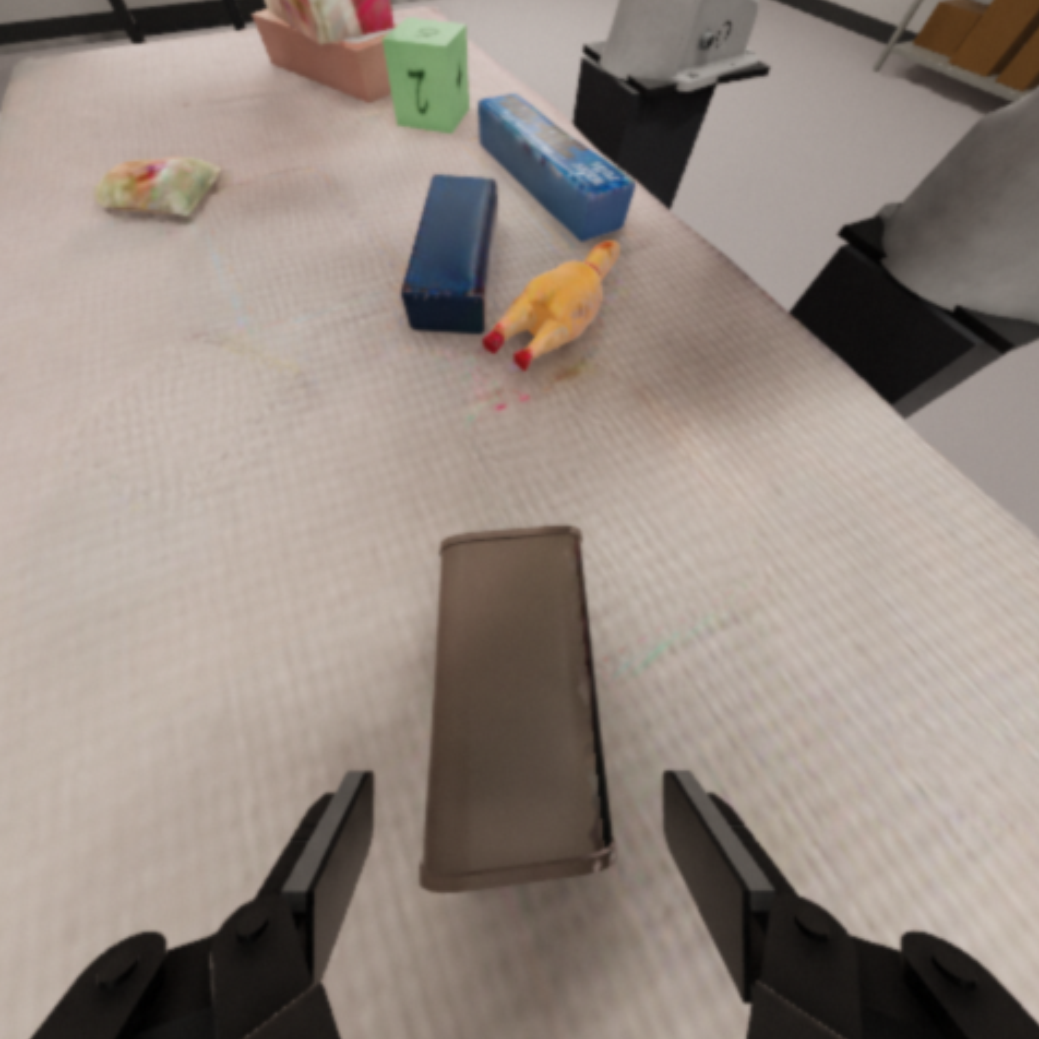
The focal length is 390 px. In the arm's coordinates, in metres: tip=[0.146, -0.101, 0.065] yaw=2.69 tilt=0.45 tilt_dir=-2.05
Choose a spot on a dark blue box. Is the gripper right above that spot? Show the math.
Dark blue box: pixel (461, 269)
Going straight down, the gripper lands at: (509, 755)
Gap right in the picture ≈ -0.031 m
Gap up in the picture ≈ 0.296 m
Picture right, in the arm's axes = (cos(yaw), sin(yaw)) = (cos(2.69), sin(2.69)) = (-0.900, 0.436)
Picture up, in the arm's axes = (-sin(yaw), cos(yaw)) = (-0.436, -0.900)
Move = gap right × picture right + gap up × picture up = -0.031 × (-0.900, 0.436) + 0.296 × (-0.436, -0.900) = (-0.101, -0.280) m
New position = tip + move = (0.146, -0.101) + (-0.101, -0.280) = (0.045, -0.381) m
Distance to move = √((-0.101)² + (-0.280)²) = 0.298 m
Lined up (within 0.02 m)? 0.298 ≥ 0.02, so no
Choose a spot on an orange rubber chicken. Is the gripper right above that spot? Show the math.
Orange rubber chicken: pixel (566, 304)
Going straight down, the gripper lands at: (509, 755)
Gap right in the picture ≈ 0.041 m
Gap up in the picture ≈ 0.258 m
Picture right, in the arm's axes = (cos(yaw), sin(yaw)) = (cos(2.69), sin(2.69)) = (-0.900, 0.436)
Picture up, in the arm's axes = (-sin(yaw), cos(yaw)) = (-0.436, -0.900)
Move = gap right × picture right + gap up × picture up = 0.041 × (-0.900, 0.436) + 0.258 × (-0.436, -0.900) = (-0.149, -0.214) m
New position = tip + move = (0.146, -0.101) + (-0.149, -0.214) = (-0.003, -0.315) m
Distance to move = √((-0.149)² + (-0.214)²) = 0.261 m
Lined up (within 0.02 m)? 0.261 ≥ 0.02, so no
